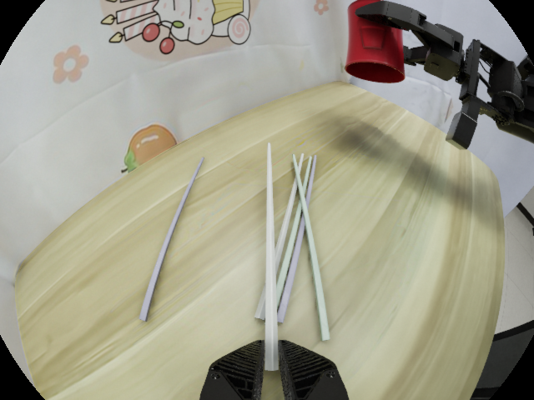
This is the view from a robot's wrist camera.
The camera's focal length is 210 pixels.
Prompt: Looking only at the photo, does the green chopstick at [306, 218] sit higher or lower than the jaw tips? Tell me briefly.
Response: In the photo, the green chopstick at [306, 218] appears higher than the jaw tips.

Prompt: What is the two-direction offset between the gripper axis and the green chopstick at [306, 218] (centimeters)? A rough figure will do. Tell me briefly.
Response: Just 4 centimeters to the right and 9 centimeters up.

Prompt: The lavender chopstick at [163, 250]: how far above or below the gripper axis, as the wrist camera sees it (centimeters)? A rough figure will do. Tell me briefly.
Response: Should be 6 centimeters up.

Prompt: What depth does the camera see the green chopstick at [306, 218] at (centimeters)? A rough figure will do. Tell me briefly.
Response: 23 centimeters or so.

